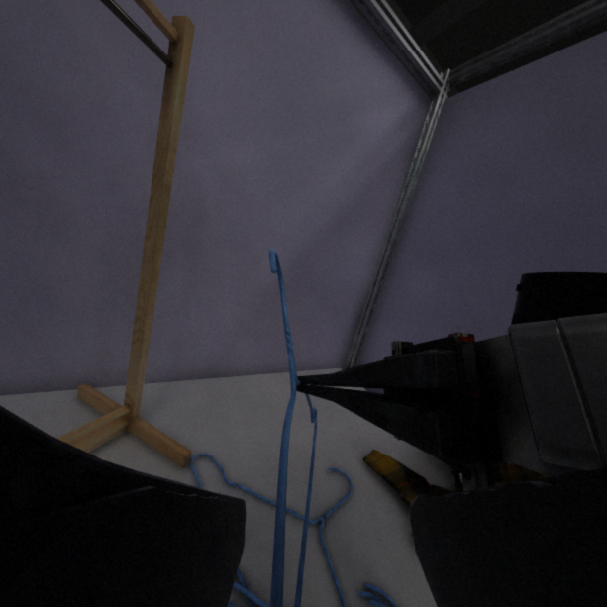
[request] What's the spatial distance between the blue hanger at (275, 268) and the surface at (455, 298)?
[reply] Best guess: 25 in.
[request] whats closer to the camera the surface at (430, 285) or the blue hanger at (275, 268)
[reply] The blue hanger at (275, 268), it seems.
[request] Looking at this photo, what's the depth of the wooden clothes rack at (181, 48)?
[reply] Somewhere near 11 in.
